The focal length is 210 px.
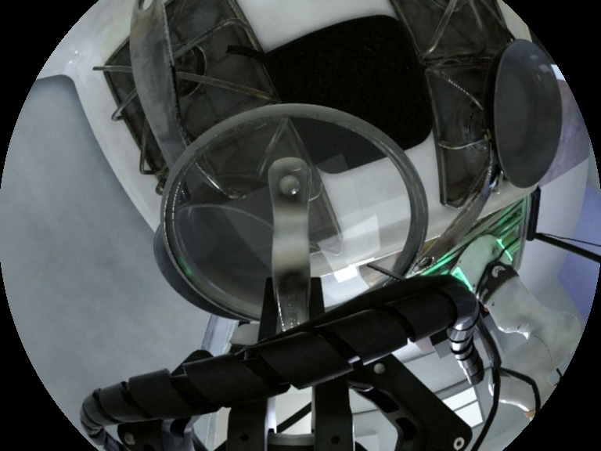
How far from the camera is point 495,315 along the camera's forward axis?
0.941 ft

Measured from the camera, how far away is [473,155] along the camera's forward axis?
24.7cm

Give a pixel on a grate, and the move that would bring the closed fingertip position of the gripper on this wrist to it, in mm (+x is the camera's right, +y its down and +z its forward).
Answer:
(142,148), offset (-198, -132, 90)

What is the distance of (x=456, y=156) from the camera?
9.92 inches

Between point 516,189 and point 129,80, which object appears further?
point 516,189

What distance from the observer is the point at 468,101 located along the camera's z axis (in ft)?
0.658

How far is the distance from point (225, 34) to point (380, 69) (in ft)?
0.636

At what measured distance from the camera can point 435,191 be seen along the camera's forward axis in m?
0.270

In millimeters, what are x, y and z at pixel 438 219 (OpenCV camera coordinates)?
(224, -10, 287)

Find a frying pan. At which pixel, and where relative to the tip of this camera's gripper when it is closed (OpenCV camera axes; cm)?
(507, 136), offset (29.6, -16.0, 6.2)

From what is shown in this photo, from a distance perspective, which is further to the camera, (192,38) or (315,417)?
(192,38)

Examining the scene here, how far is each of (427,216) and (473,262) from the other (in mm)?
464

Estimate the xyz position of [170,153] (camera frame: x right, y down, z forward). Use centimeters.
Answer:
(-8.6, -4.8, 11.4)

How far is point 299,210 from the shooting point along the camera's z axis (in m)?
0.091

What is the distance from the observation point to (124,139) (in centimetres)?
22.1

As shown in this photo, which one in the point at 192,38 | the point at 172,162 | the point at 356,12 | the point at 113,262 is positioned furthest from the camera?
the point at 113,262

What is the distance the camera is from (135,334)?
8.70 inches

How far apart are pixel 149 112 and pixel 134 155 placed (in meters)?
0.222

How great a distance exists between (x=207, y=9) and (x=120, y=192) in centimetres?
32.7
